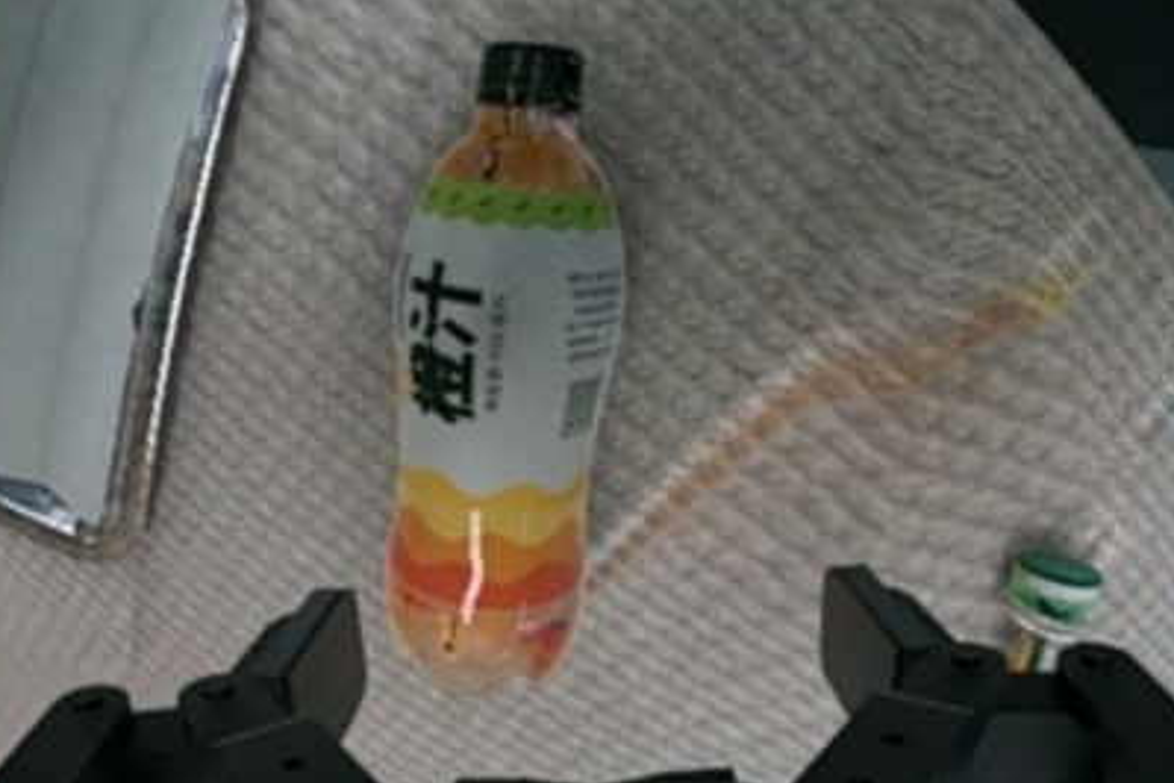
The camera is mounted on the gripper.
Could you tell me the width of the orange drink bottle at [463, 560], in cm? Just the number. 6.0
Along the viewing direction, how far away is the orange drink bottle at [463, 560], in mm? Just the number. 242
